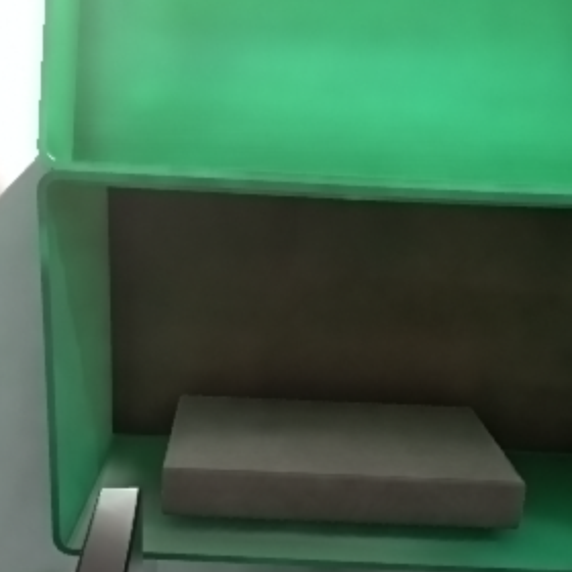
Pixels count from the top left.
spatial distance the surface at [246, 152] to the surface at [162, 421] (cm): 9
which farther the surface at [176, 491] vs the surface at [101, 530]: surface at [176, 491]
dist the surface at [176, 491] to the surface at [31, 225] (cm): 8
